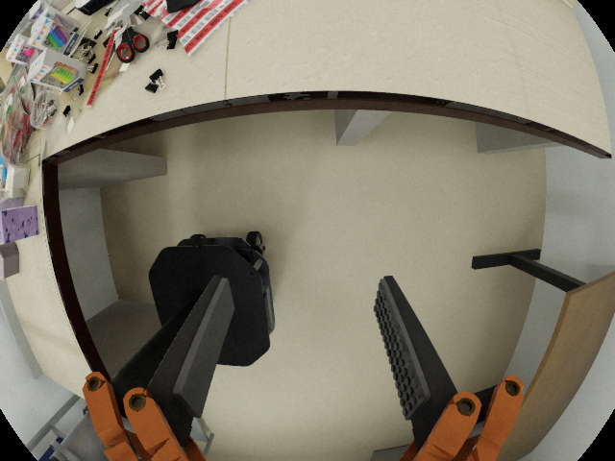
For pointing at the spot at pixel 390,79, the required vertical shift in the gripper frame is up.
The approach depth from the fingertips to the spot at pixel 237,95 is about 30 centimeters.
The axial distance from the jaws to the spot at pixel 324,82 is 30 centimeters.
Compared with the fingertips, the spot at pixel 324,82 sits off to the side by 3 centimeters right.
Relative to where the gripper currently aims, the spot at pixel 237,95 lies 11 centimeters left and 13 centimeters up.
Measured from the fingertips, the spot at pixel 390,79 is 37 centimeters away.
